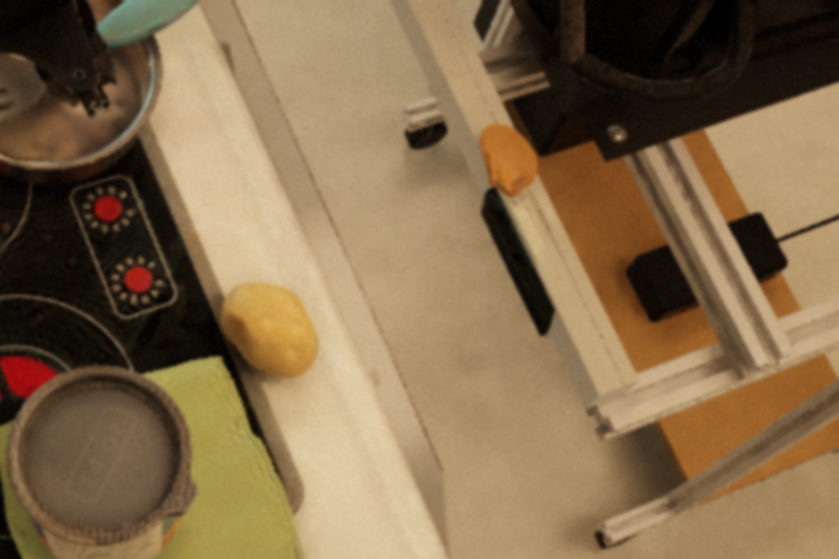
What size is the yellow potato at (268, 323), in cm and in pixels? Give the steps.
Actual size ~ 4.8 cm
Edge pixels: (237, 284), (306, 371)
Size in the image = sqrt((306 - 237)**2 + (371 - 284)**2) = 111 px
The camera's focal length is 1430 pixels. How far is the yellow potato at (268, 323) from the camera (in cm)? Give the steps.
Depth = focal length * actual size / size in the image = 1430 * 4.8 / 111 = 61.8 cm
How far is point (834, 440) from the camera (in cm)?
131.3
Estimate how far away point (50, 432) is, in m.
0.521
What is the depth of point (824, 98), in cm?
154.2
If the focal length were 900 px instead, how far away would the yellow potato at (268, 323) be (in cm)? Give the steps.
Depth = focal length * actual size / size in the image = 900 * 4.8 / 111 = 38.9 cm
